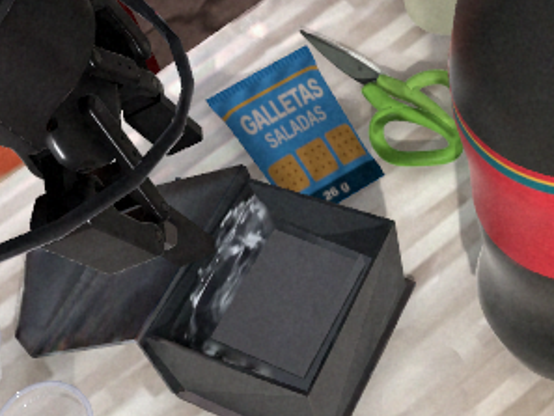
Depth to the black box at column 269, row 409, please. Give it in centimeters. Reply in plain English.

That's 62 cm.

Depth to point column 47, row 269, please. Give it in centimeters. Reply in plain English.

That's 73 cm.

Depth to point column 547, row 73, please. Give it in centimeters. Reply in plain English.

That's 41 cm.

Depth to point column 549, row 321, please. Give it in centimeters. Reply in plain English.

That's 57 cm.

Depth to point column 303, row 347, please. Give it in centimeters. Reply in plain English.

That's 63 cm.

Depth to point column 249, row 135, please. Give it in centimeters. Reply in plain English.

That's 74 cm.

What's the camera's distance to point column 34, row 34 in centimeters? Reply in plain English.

About 46 cm.

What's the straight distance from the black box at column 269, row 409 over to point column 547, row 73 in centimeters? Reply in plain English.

It's about 27 cm.

